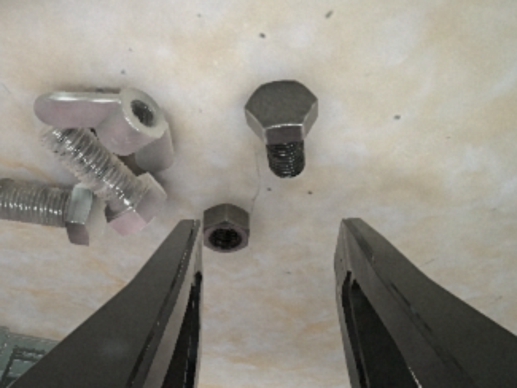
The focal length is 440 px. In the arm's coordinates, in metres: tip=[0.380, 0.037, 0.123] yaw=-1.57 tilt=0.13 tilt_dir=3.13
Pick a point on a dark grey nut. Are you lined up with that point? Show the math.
Dark grey nut: pixel (231, 237)
Spot straight below the gripper: (264, 142)
Gap right in the picture ~ -0.012 m
Gap up in the picture ~ -0.067 m
Picture right, in the arm's axes = (cos(yaw), sin(yaw)) = (cos(-1.57), sin(-1.57)) = (0.001, -1.000)
Picture up, in the arm's axes = (-sin(yaw), cos(yaw)) = (1.000, 0.001)
Move = gap right * picture right + gap up * picture up = -0.012 * (0.001, -1.000) + (-0.067) * (1.000, 0.001) = (-0.067, 0.012) m
Goal = tip + move = (0.380, 0.037) + (-0.067, 0.012) = (0.313, 0.049) m
Distance to move = sqrt((-0.067)**2 + 0.012**2) = 0.068 m
Lined up (within 0.02 m)? 0.068 >= 0.02, so no
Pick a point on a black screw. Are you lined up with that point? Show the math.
Black screw: pixel (283, 105)
Spot straight below the gripper: (264, 142)
Gap right in the picture ~ 0.006 m
Gap up in the picture ~ 0.011 m
Picture right, in the arm's axes = (cos(yaw), sin(yaw)) = (cos(-1.57), sin(-1.57)) = (0.001, -1.000)
Picture up, in the arm's axes = (-sin(yaw), cos(yaw)) = (1.000, 0.001)
Move = gap right * picture right + gap up * picture up = 0.006 * (0.001, -1.000) + 0.011 * (1.000, 0.001) = (0.011, -0.006) m
Goal = tip + move = (0.380, 0.037) + (0.011, -0.006) = (0.391, 0.031) m
Distance to move = sqrt(0.011**2 + (-0.006)**2) = 0.013 m
Lined up (within 0.02 m)? 0.013 < 0.02, so yes
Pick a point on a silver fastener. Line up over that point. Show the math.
Silver fastener: pixel (113, 118)
Spot straight below the gripper: (264, 142)
Gap right in the picture ~ -0.048 m
Gap up in the picture ~ 0.008 m
Picture right, in the arm's axes = (cos(yaw), sin(yaw)) = (cos(-1.57), sin(-1.57)) = (0.001, -1.000)
Picture up, in the arm's axes = (-sin(yaw), cos(yaw)) = (1.000, 0.001)
Move = gap right * picture right + gap up * picture up = -0.048 * (0.001, -1.000) + 0.008 * (1.000, 0.001) = (0.008, 0.048) m
Goal = tip + move = (0.380, 0.037) + (0.008, 0.048) = (0.388, 0.085) m
Distance to move = sqrt(0.008**2 + 0.048**2) = 0.049 m
Already lined up (within 0.02 m)? 0.049 >= 0.02, so no
